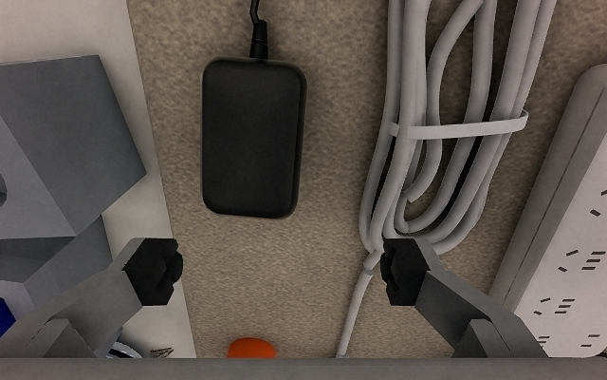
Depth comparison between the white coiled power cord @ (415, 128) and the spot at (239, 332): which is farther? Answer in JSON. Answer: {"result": "spot at (239, 332)"}
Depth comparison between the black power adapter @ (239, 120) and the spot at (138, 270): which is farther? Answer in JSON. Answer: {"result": "black power adapter @ (239, 120)"}
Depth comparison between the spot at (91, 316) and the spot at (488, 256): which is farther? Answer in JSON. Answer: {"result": "spot at (488, 256)"}
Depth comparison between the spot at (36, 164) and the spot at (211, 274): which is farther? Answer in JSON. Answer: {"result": "spot at (211, 274)"}
